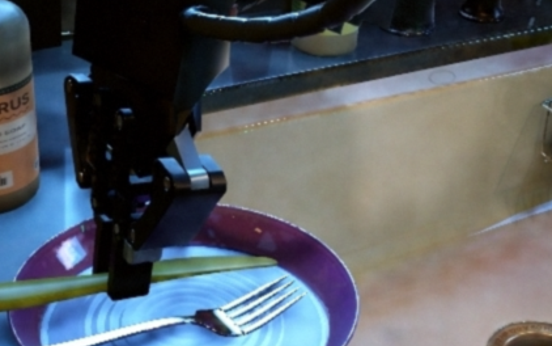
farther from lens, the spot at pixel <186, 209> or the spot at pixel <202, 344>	the spot at pixel <202, 344>
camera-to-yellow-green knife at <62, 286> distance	504 mm
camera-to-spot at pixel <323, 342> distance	531 mm
